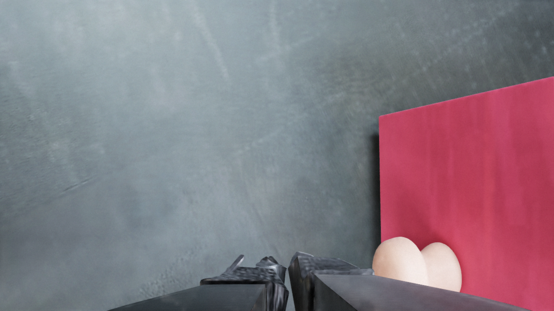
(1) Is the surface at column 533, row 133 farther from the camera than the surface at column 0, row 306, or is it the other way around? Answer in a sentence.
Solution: My answer is the surface at column 0, row 306.
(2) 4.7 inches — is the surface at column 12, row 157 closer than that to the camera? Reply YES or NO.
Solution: NO
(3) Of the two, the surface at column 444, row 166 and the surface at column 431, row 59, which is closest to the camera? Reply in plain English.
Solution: The surface at column 444, row 166, by the look of it.
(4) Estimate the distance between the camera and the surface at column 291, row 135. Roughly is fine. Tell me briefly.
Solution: 7 inches from the camera.
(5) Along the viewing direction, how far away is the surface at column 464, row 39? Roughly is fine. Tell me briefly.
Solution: Roughly 8 inches.
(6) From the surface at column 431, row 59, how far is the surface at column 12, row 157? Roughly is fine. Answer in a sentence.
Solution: It's about 7 inches.
